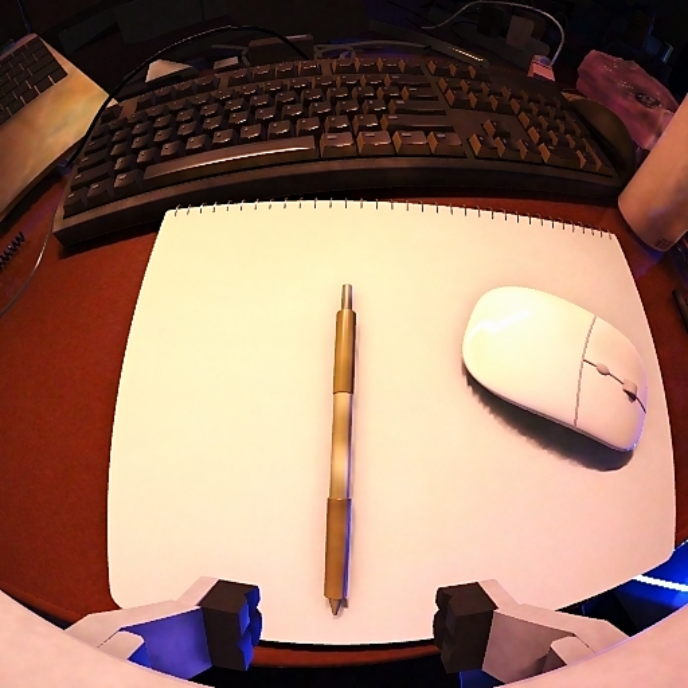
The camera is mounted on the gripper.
Query: So how far away from us is the pen @ <339, 479> in this picture? Answer in m. Answer in JSON.
Result: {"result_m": 0.123}
Query: So how far away from us is pixel <265, 363> in this picture? Answer in m. Answer in JSON.
Result: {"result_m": 0.148}
Query: So how far away from us is the white computer mouse @ <559, 378> in this picture? Answer in m. Answer in JSON.
Result: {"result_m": 0.126}
Query: So how far away from us is the black keyboard @ <472, 135> in this picture? Answer in m. Answer in JSON.
Result: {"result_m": 0.201}
Query: So how far away from us is pixel <214, 567> in this picture? Answer in m. Answer in JSON.
Result: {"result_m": 0.114}
Query: So how far away from us is pixel <143, 389> in this picture? Answer in m. Answer in JSON.
Result: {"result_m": 0.142}
Query: Which is at a greater distance from the camera, pixel <475, 382> or pixel <386, 164>? Answer in JSON.
Result: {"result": "pixel <386, 164>"}
